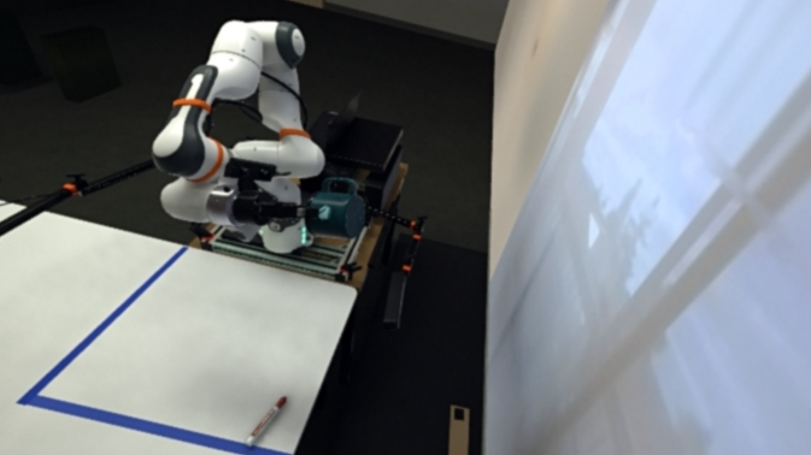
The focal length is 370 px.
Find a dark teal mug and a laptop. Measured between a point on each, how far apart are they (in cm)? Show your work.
Dark teal mug: pixel (342, 207), depth ~ 74.7 cm
Laptop: pixel (358, 134), depth ~ 156.9 cm
Offset across the image ~ 31.8 cm
Depth offset = 156.9 - 74.7 = 82.2 cm
Straight-line distance = sqrt(offset across the image**2 + depth offset**2) = sqrt(31.8**2 + 82.2**2) = 88.1 cm
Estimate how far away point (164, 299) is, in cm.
108.6
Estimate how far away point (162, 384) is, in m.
0.91
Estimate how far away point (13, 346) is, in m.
0.91
